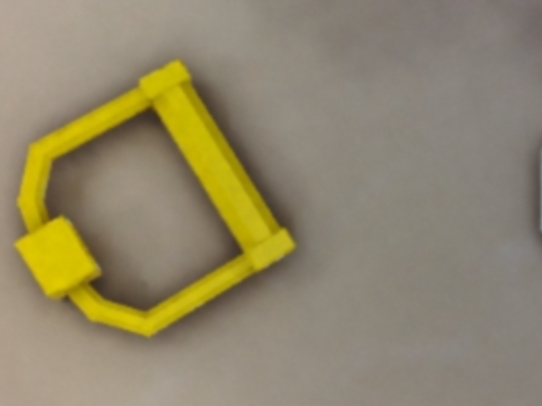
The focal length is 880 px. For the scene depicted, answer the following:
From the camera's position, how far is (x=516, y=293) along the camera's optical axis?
396mm

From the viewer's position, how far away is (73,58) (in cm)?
39.8

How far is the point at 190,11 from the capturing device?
0.40 meters

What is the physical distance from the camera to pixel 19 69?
39.5cm

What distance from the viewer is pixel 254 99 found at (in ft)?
1.31

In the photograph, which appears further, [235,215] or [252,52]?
[252,52]

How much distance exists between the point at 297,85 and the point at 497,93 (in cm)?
9.5

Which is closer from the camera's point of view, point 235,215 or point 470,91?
point 235,215

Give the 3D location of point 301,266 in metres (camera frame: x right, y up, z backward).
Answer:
(0.014, -0.028, -0.391)

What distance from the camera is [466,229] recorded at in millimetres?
399

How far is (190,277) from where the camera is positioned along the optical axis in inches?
15.24

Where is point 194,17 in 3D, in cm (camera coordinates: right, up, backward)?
(-3.4, 8.3, -40.4)

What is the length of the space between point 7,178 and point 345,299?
15.4cm

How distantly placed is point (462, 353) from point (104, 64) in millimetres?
205

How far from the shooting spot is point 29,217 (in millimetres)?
369

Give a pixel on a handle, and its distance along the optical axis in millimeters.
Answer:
(211, 163), 375 millimeters

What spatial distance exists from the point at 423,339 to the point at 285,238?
0.08 m

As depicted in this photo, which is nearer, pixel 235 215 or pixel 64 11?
pixel 235 215
